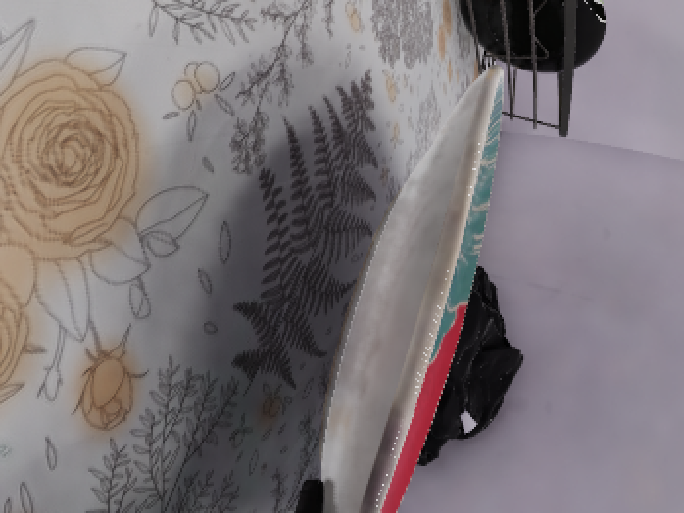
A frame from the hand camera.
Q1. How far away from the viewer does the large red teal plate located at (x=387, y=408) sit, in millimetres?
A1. about 63 mm

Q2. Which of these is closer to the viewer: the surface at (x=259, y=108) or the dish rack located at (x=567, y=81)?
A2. the surface at (x=259, y=108)

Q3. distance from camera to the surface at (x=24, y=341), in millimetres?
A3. about 67 mm

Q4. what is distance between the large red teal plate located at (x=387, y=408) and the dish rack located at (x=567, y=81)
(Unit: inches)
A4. about 15.7 in

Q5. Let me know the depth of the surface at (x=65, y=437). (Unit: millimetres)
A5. about 76 mm

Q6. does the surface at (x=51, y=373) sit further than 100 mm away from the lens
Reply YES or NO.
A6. NO

